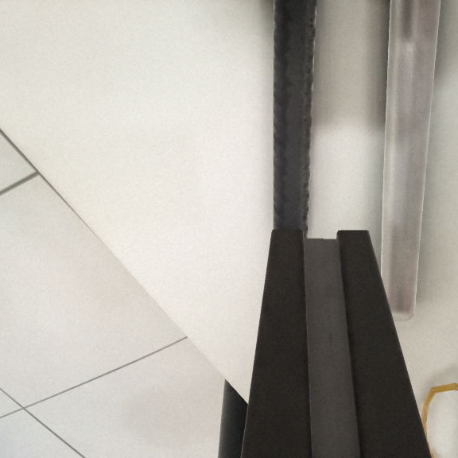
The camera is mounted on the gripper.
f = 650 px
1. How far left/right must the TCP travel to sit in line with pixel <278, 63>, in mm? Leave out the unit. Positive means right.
-6
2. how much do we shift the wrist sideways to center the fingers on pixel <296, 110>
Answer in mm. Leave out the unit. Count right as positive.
-3
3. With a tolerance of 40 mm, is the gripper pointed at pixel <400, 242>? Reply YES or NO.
YES
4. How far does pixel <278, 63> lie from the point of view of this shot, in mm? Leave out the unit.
117
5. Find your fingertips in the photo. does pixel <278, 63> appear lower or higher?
higher
